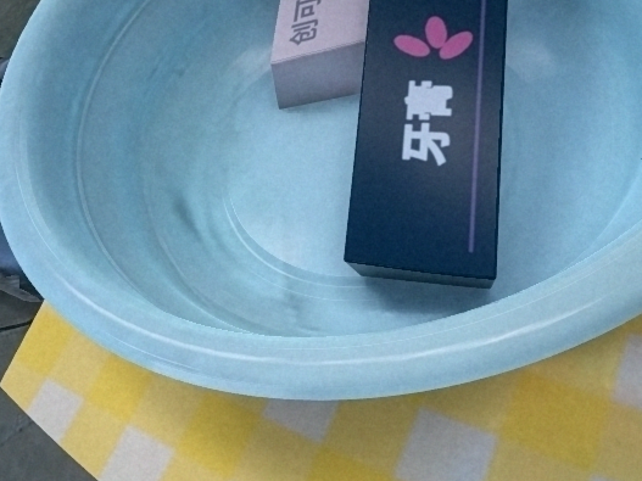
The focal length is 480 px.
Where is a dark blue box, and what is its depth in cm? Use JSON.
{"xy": [397, 174], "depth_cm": 17.0}
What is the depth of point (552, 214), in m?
0.184
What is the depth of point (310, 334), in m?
0.188
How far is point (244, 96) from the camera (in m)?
0.270
